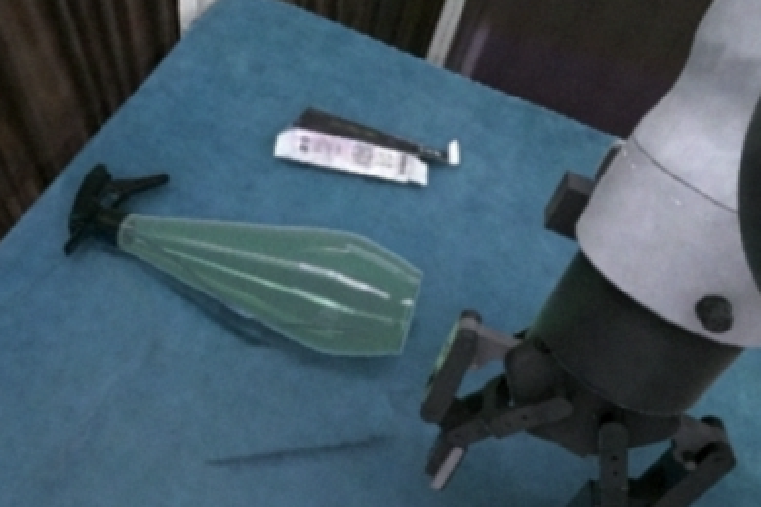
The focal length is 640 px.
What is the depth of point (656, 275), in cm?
23.3
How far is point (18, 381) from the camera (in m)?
0.463
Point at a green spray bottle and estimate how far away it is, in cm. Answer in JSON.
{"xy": [274, 279], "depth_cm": 44.7}
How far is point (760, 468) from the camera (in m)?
0.497
